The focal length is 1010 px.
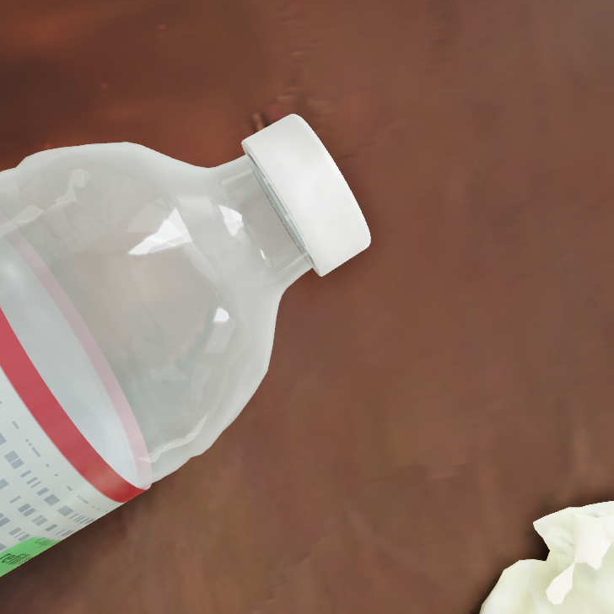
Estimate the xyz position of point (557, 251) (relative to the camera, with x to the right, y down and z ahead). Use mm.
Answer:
(53, -12, 216)

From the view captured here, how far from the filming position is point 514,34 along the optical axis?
22.0cm

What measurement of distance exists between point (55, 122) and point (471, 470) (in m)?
0.12

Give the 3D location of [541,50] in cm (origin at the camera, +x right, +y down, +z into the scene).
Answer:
(5.1, -5.5, 22.0)

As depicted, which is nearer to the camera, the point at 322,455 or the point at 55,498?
the point at 55,498

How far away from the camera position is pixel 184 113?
22.1 cm

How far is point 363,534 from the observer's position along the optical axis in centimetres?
21.3

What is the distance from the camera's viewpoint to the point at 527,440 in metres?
0.21

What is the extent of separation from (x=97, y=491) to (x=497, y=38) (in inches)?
5.04

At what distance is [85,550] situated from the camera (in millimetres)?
214

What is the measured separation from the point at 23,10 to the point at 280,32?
5.8cm

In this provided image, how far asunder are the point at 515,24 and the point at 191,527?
0.13 m

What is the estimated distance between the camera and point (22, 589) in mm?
214

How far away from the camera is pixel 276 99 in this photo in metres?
0.22

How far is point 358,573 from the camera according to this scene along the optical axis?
21.2 cm

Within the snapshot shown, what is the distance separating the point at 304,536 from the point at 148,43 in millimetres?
112

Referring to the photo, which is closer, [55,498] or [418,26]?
[55,498]

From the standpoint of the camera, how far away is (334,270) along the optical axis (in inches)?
8.55

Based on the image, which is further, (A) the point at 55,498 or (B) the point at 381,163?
(B) the point at 381,163

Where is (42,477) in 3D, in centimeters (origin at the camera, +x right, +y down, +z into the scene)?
(-4.2, 2.7, 16.1)

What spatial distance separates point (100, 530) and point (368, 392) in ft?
0.21
